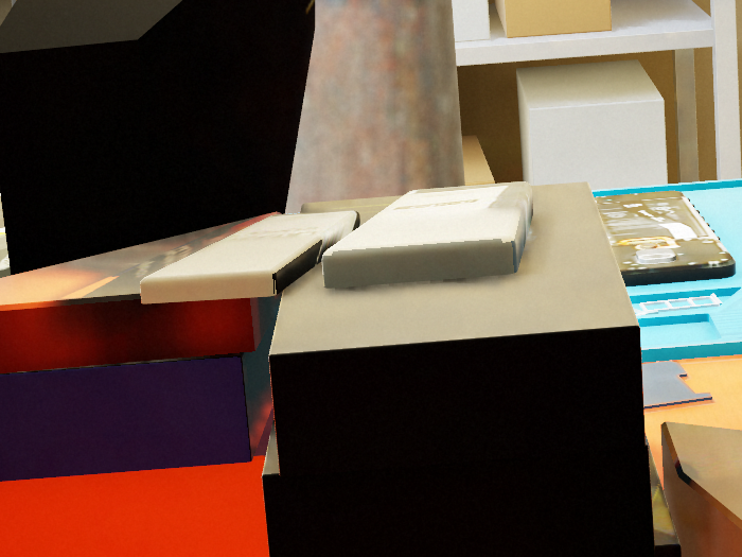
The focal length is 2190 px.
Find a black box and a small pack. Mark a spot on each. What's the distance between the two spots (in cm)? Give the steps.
Black box: at (443, 522), depth ≈ 63.7 cm
Small pack: at (446, 246), depth ≈ 68.2 cm
Difference across the image ≈ 8.1 cm
Depth difference = 68.2 − 63.7 = 4.5 cm
Straight-line distance = √(difference across the image² + depth difference²) = √(8.1² + 4.5²) = 9.3 cm
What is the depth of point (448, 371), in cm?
62.2
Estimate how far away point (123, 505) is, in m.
0.71
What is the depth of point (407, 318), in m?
0.65
